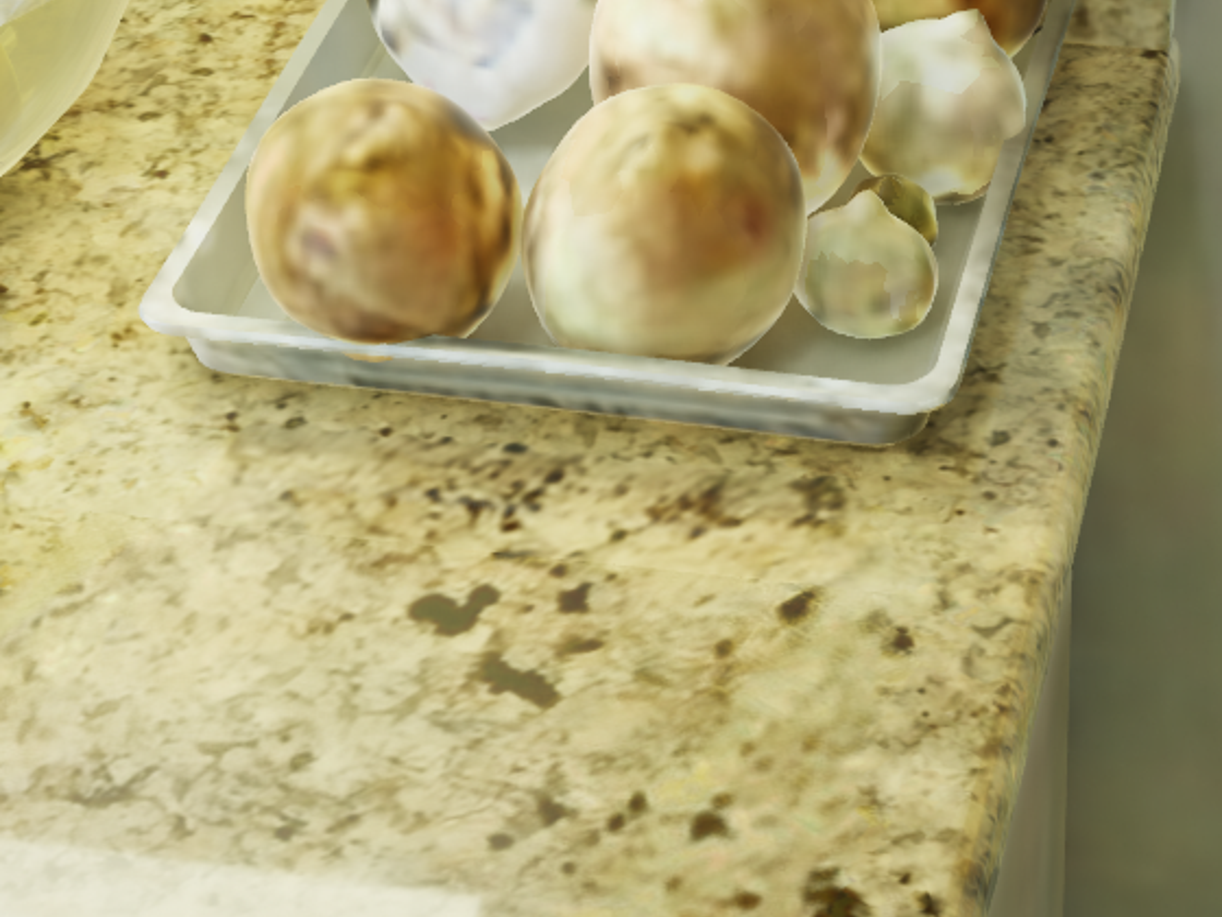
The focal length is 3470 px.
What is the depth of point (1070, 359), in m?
1.160
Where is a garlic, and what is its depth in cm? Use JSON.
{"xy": [839, 276], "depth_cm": 114.4}
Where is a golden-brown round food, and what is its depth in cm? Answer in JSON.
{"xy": [426, 188], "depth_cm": 110.6}
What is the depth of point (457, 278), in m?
1.112
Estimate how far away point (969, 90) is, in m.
1.200
